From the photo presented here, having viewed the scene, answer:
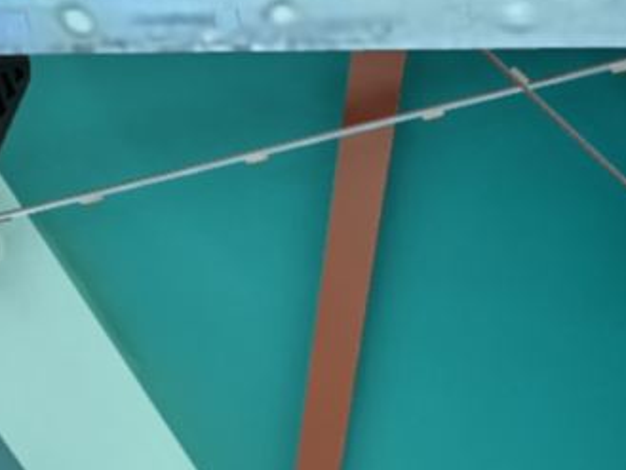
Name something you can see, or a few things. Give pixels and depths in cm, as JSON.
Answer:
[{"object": "led strip", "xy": [27, 18], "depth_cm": 19.0}]

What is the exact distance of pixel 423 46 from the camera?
0.559 feet

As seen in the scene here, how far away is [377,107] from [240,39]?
0.05 m

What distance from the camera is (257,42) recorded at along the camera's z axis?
179 mm

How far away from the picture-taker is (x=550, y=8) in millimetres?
162

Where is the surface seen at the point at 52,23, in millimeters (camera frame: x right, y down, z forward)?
(-38, -31, 189)

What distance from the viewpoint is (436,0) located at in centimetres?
16.7

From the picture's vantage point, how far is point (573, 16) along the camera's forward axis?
161 mm

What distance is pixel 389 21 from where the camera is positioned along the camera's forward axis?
0.560 ft

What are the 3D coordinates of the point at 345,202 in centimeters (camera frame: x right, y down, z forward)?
(0.6, -0.6, 23.3)

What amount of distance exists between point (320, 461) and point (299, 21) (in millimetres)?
117

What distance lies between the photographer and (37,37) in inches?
7.51

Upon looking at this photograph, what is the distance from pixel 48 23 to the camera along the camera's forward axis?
0.19m
